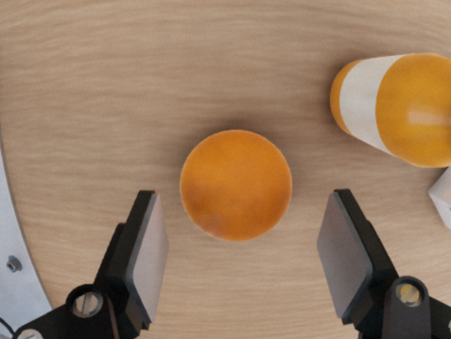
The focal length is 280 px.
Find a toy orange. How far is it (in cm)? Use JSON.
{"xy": [234, 205], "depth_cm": 9.8}
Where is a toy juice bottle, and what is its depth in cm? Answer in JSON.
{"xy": [431, 91], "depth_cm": 6.6}
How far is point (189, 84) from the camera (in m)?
0.14
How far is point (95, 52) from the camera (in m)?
0.13
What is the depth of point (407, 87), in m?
0.07
